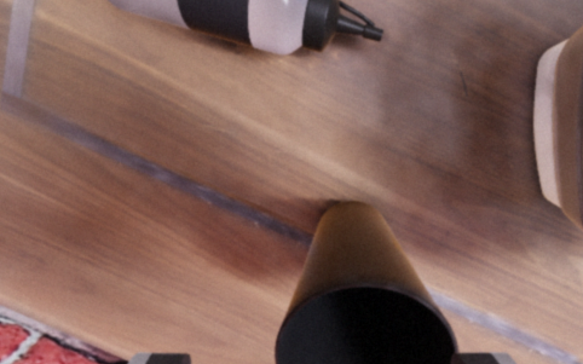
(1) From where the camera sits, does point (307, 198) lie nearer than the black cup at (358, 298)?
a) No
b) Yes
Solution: a) No
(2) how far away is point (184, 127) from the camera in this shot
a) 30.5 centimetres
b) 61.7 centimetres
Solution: a) 30.5 centimetres
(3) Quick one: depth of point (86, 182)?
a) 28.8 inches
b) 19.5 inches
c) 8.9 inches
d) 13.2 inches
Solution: d) 13.2 inches
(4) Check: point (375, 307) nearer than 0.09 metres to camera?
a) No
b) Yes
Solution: a) No
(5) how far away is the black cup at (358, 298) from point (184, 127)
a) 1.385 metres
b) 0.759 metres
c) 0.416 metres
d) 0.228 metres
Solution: d) 0.228 metres
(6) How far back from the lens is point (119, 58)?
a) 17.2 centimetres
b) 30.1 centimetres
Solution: b) 30.1 centimetres
